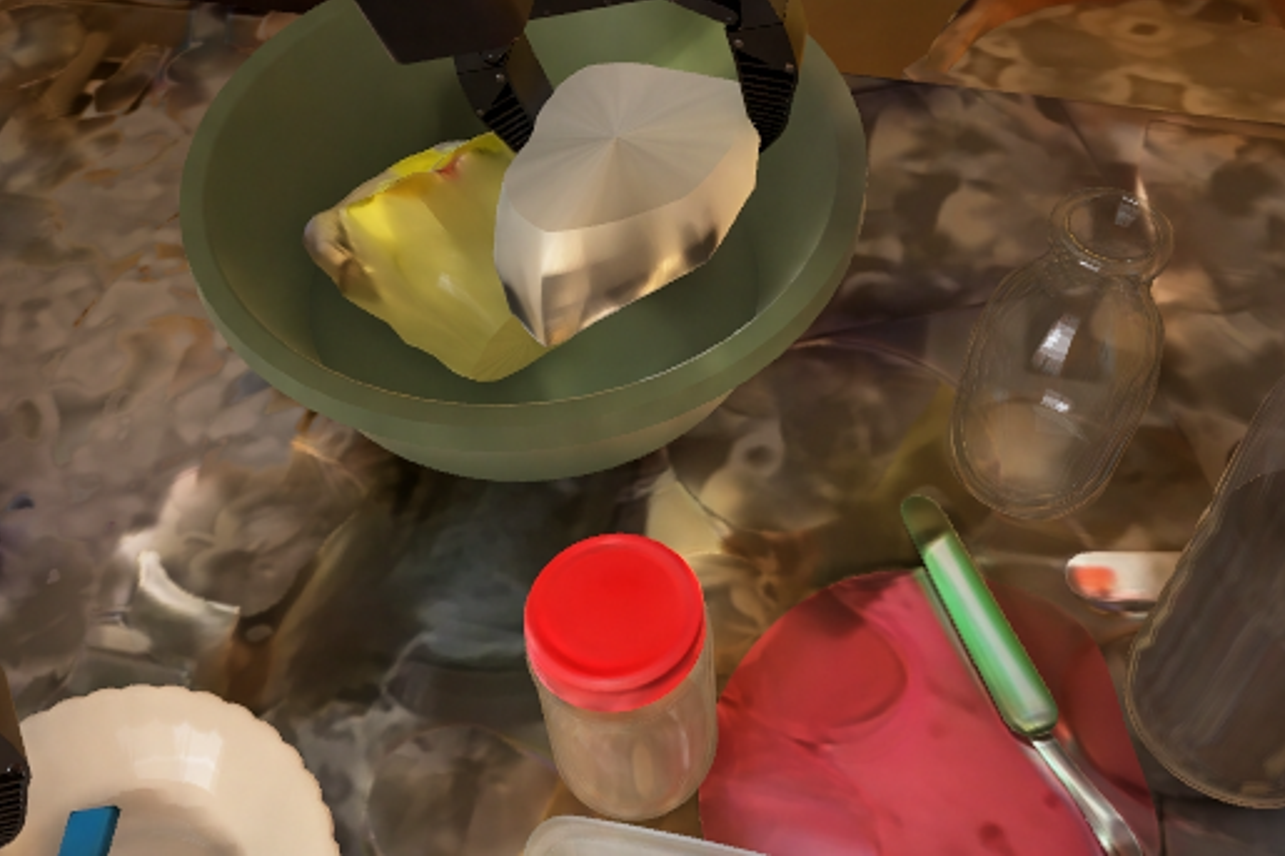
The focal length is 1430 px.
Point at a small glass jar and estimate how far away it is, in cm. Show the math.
Position in the image: (1051, 350)
Endpoints: (981, 309), (1152, 395)
Size in the image = √((1152 - 981)² + (395 - 309)²) = 191 px
Real size ≈ 6.8 cm
Distance = focal length · real size / size in the image = 1430 · 6.8 / 191 = 50.9 cm
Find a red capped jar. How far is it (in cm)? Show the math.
Position in the image: (640, 772)
Endpoints: (551, 746), (715, 699)
Size in the image = √((715 - 551)² + (746 - 699)²) = 171 px
Real size ≈ 5.9 cm
Distance = focal length · real size / size in the image = 1430 · 5.9 / 171 = 49.3 cm
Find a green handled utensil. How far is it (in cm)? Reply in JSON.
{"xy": [996, 660], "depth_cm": 53.3}
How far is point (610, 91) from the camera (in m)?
0.597
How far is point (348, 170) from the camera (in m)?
0.710
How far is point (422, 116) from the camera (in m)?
0.724
